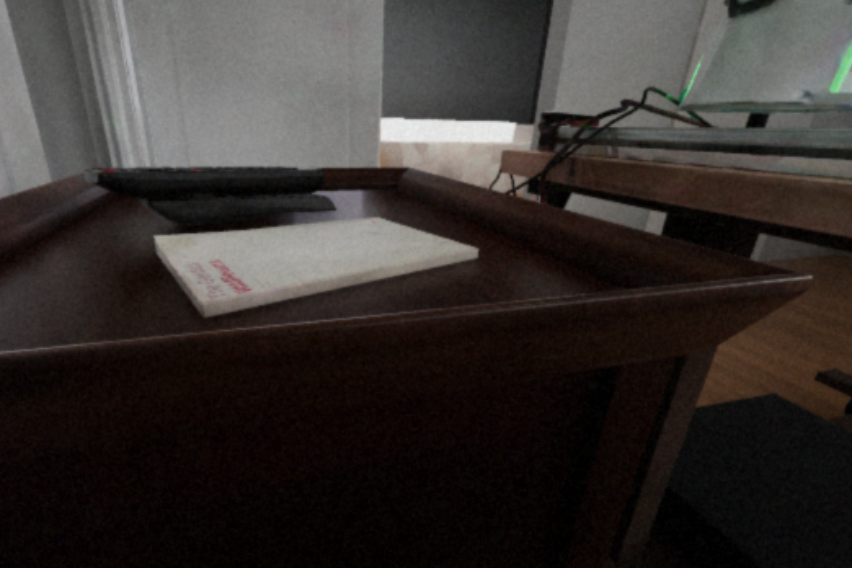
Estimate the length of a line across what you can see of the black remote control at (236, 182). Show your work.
Real size ≈ 20.0 cm
Edges: (93, 182), (323, 182)
Size in the image = 323 - 93 = 230 px
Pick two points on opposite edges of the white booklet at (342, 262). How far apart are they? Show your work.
Real size ≈ 19.1 cm
Edges: (173, 277), (478, 251)
Size in the image = √((478 - 173)² + (277 - 251)²) = 306 px
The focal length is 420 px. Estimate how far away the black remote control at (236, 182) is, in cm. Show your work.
Distance = focal length × real size / size in the image = 420 × 20.0 / 230 = 36.5 cm
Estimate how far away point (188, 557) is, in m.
0.20
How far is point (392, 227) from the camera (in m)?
0.35
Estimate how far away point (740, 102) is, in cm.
41.7
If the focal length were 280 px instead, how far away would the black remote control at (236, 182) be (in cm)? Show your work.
Distance = focal length × real size / size in the image = 280 × 20.0 / 230 = 24.3 cm
